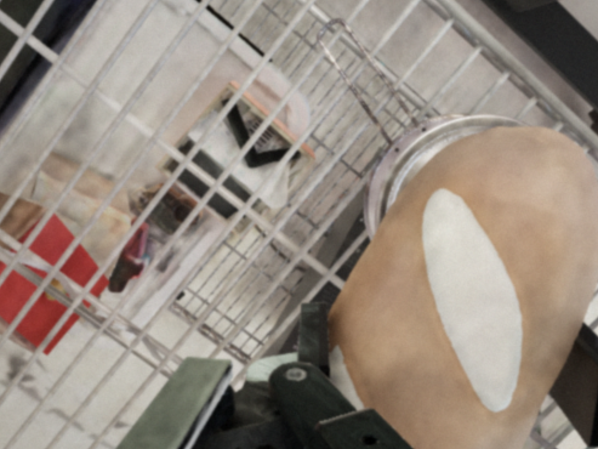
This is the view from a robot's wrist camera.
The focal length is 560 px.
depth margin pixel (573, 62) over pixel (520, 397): 29 in
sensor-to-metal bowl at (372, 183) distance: 12 in
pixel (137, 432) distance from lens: 4 in
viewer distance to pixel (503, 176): 5 in
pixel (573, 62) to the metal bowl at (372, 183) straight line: 29 in
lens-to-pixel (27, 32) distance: 11 in
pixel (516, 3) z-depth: 33 in
